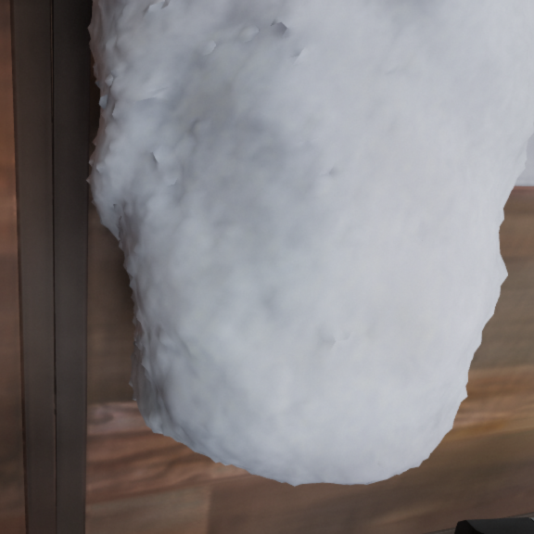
**Question:** Tell me which is closer to the gripper: point (506, 460) or point (282, 376).
**Answer:** Point (282, 376).

**Question:** How far do I need to slide sideways to line up with point (228, 145)? Don't use digits.
**Answer:** Right by six millimetres.

**Question:** State the up/down offset of point (228, 145) from the gripper's pointing line in the gripper frame. Don't use digits.
**Answer:** Up by sixty-seven millimetres.

